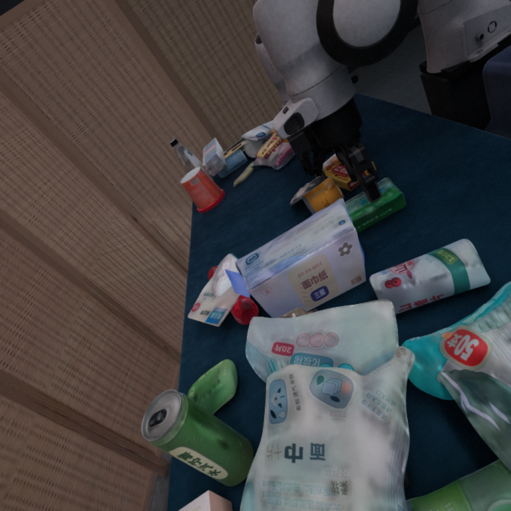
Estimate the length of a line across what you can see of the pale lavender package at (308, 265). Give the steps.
Physical size ≈ 17.4 cm
Edge pixels: (254, 298), (357, 236)
Size in pixels = √((357 - 254)² + (298 - 236)²) = 120 px
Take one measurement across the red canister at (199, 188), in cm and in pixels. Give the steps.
Physical size ≈ 9.3 cm
Edge pixels: (189, 196), (211, 179)
Size in pixels = √((211 - 189)² + (196 - 179)²) = 28 px
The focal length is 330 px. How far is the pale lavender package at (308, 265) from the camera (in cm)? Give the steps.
Depth = focal length × physical size / size in pixels = 330 × 17.4 / 120 = 47.8 cm
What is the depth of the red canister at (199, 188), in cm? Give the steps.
Depth = focal length × physical size / size in pixels = 330 × 9.3 / 28 = 109.6 cm
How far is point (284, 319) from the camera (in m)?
0.42
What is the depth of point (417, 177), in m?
0.63
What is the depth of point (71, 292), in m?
1.38
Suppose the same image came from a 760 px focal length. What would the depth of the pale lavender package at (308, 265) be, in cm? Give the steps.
Depth = focal length × physical size / size in pixels = 760 × 17.4 / 120 = 110.2 cm
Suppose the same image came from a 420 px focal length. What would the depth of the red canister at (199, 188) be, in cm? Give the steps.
Depth = focal length × physical size / size in pixels = 420 × 9.3 / 28 = 139.5 cm
